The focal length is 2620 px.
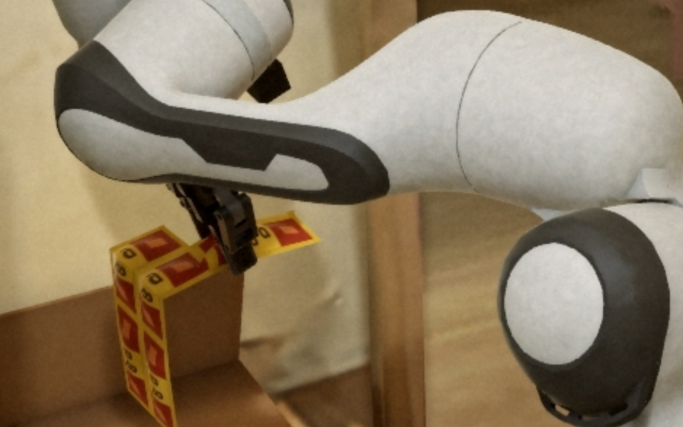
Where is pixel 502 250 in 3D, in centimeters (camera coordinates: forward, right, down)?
(205.5, 12.6, 2.9)

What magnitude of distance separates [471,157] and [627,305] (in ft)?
0.56

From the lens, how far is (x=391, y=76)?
5.156 ft

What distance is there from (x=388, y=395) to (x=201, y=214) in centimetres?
25.3

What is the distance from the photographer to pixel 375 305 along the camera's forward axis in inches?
80.00

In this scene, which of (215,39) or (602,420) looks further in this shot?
(215,39)

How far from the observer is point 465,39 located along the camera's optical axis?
1558 mm

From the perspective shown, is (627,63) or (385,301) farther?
(385,301)

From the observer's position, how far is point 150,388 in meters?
2.03

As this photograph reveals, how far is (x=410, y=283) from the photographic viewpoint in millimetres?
2024

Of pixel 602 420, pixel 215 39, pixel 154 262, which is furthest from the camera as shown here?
pixel 154 262

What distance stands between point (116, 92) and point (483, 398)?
576 mm

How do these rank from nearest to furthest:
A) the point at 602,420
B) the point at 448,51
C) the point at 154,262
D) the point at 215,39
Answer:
the point at 602,420, the point at 448,51, the point at 215,39, the point at 154,262

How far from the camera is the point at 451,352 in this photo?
208.0 centimetres

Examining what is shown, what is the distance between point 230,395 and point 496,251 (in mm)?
286

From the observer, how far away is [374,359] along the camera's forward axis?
206.4 centimetres

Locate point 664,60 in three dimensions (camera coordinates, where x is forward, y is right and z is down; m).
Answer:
(2.039, 0.251, -0.119)

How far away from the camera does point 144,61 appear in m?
1.67

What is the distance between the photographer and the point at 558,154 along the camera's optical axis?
1.50 m

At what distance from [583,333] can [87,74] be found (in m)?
0.41

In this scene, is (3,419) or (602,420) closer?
(602,420)

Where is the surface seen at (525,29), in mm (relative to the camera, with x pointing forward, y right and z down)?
(1553, 109, -109)

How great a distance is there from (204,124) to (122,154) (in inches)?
3.03
